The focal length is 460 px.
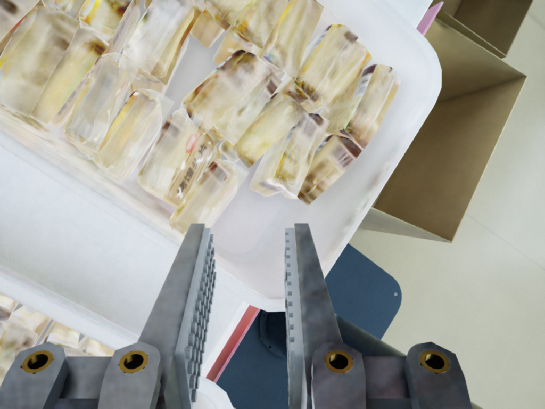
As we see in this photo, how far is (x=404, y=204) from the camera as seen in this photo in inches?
56.09

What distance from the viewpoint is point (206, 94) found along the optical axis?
0.284m

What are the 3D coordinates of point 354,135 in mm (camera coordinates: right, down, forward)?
(56, -47, 316)

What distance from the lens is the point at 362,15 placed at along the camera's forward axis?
31.8 centimetres

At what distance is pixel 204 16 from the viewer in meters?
0.298

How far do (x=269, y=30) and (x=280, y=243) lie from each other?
0.498 ft

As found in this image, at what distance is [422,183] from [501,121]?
279 mm

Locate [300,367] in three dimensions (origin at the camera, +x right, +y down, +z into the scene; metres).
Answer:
(0.007, 0.038, 0.109)

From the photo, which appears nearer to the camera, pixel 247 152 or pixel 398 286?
pixel 247 152

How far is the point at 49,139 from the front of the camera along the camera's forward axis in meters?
0.318

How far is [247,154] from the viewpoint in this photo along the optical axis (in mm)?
303

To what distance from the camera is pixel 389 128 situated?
1.083 ft

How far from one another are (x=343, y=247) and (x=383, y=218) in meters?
0.881

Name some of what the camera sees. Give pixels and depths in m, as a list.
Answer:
- pale yellow food packet [219, 195]: 0.283 m

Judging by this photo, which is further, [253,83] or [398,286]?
[398,286]

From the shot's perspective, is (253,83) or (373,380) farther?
(253,83)

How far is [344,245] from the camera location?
29.9 cm

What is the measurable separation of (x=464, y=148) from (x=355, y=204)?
111.1 cm
